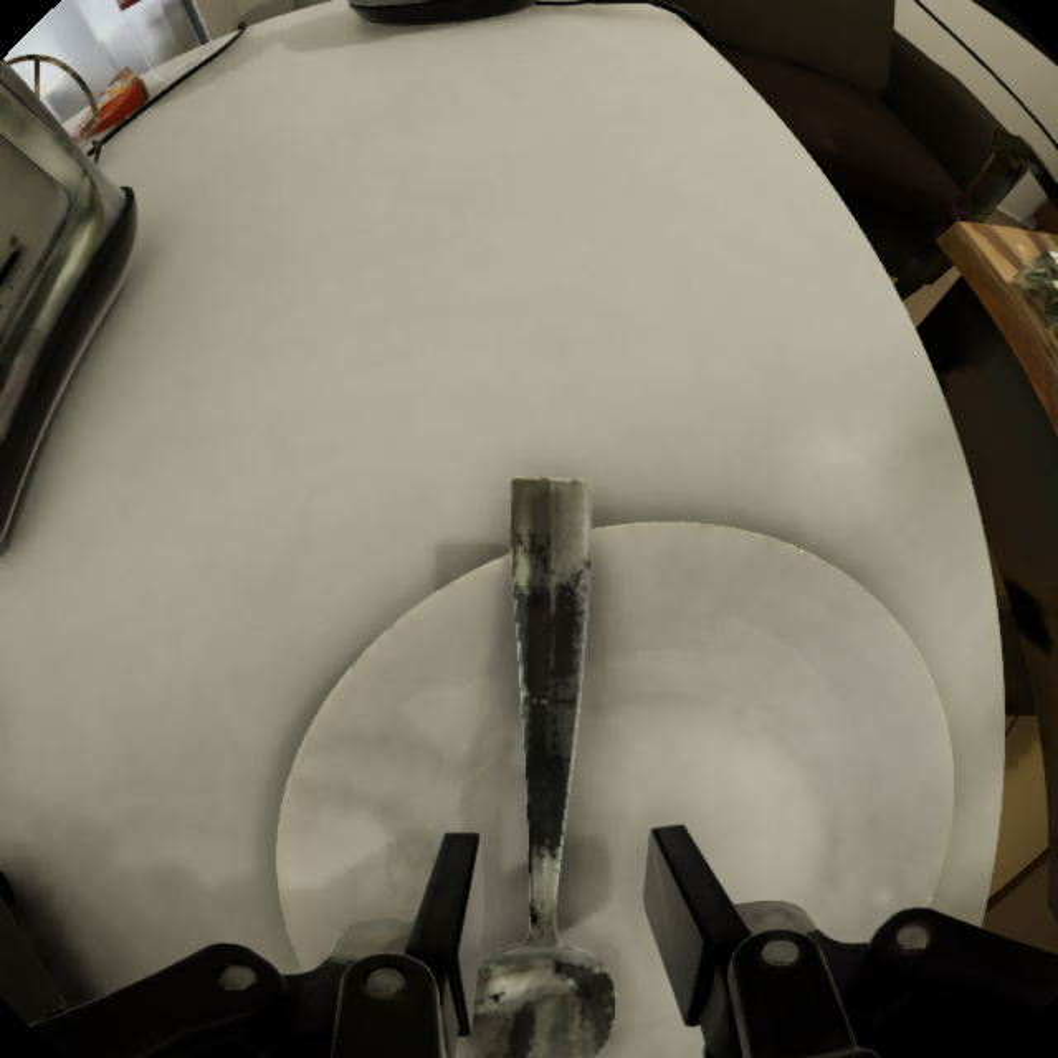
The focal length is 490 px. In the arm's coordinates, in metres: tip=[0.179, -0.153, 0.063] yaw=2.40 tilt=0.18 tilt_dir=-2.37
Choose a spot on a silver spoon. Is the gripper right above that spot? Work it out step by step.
Silver spoon: pixel (554, 551)
Where the gripper would land: (559, 846)
Gap right in the image ≈ -0.002 m
Gap up in the image ≈ 0.066 m
Image right, in the arm's axes = (cos(yaw), sin(yaw)) = (cos(2.40), sin(2.40)) = (-0.737, 0.675)
Image up, in the arm's axes = (-sin(yaw), cos(yaw)) = (-0.675, -0.737)
Move = gap right × image right + gap up × image up = -0.002 × (-0.737, 0.675) + 0.066 × (-0.675, -0.737) = (-0.043, -0.050) m
Goal = tip + move = (0.179, -0.153) + (-0.043, -0.050) = (0.136, -0.203) m
Length of the move = √((-0.043)² + (-0.050)²) = 0.066 m
Lined up (within 0.02 m)? 0.066 ≥ 0.02, so no
